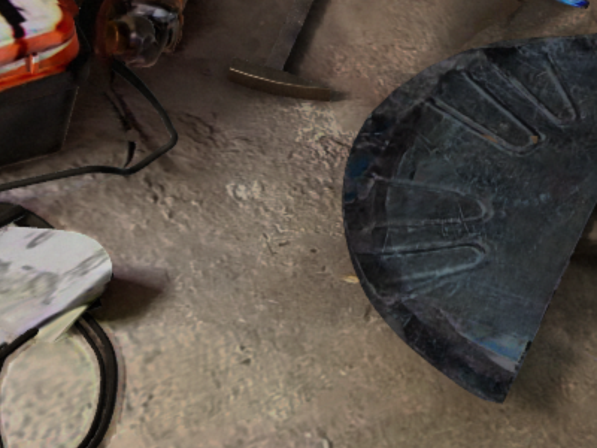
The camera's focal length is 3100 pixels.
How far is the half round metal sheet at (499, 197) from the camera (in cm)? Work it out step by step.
Real span ≈ 27.3 cm
Edge pixels: (358, 131), (581, 236)
Apparent span = sqrt((581 - 358)^2 + (236 - 131)^2) = 246 px
Depth = focal length * real span / apparent span = 3100 * 27.3 / 246 = 344.0 cm
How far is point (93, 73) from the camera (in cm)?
349.8
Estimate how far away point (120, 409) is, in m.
3.203
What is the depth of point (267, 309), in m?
3.308
